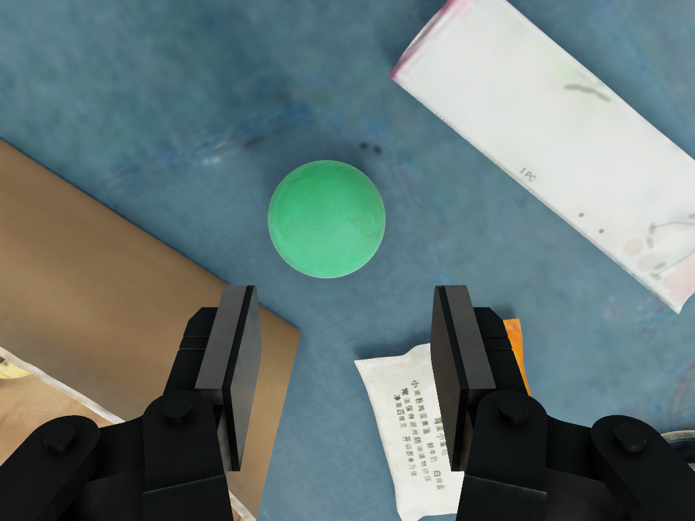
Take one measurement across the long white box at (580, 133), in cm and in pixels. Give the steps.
Actual size: about 6.0 cm
Endpoints: (532, 193), (615, 92)
Size in the image = sqrt((615 - 532)^2 + (193 - 92)^2) = 131 px
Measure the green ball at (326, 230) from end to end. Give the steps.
Actual size: about 6.1 cm
Endpoints: (326, 160), (326, 277)
Size in the image = 277 - 160 = 117 px
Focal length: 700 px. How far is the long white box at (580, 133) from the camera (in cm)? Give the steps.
Distance from the camera = focal length * actual size / size in the image = 700 * 6.0 / 131 = 32.1 cm
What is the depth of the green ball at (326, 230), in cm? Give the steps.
Distance from the camera = focal length * actual size / size in the image = 700 * 6.1 / 117 = 36.5 cm
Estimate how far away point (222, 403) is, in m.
0.130
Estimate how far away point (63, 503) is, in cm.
10.9
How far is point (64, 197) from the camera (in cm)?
39.0
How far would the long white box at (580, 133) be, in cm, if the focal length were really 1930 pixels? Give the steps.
Distance from the camera = focal length * actual size / size in the image = 1930 * 6.0 / 131 = 88.4 cm
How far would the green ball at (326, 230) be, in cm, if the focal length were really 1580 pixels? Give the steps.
Distance from the camera = focal length * actual size / size in the image = 1580 * 6.1 / 117 = 82.4 cm
